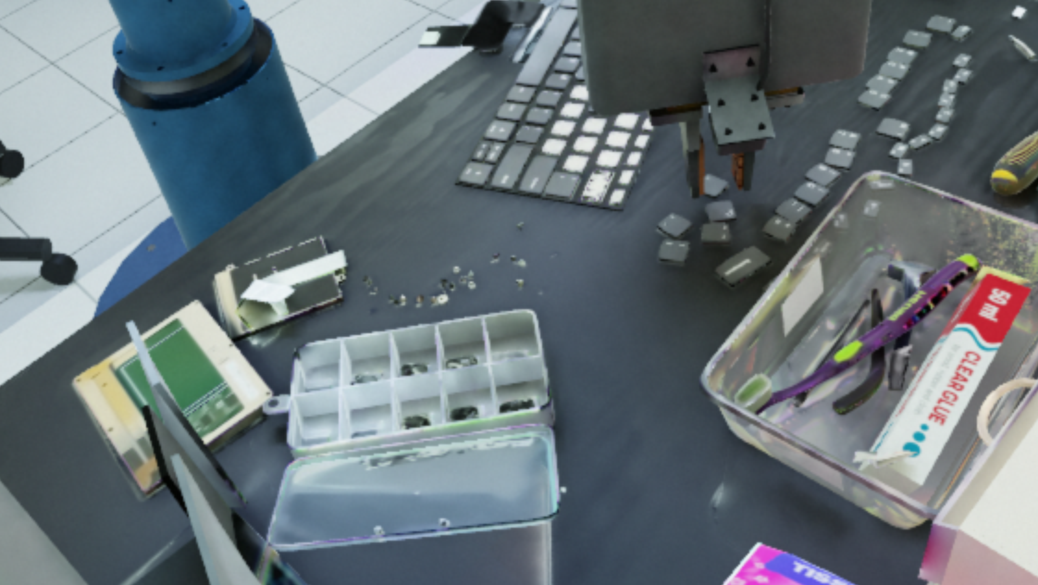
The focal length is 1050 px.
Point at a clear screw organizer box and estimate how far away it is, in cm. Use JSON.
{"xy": [419, 491], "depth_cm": 47.5}
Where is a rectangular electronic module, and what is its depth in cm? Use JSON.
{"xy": [302, 267], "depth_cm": 62.1}
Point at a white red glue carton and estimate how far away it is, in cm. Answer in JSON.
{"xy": [909, 452], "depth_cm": 43.5}
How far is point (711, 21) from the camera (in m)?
0.494
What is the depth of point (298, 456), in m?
0.511
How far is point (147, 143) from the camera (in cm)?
100.6
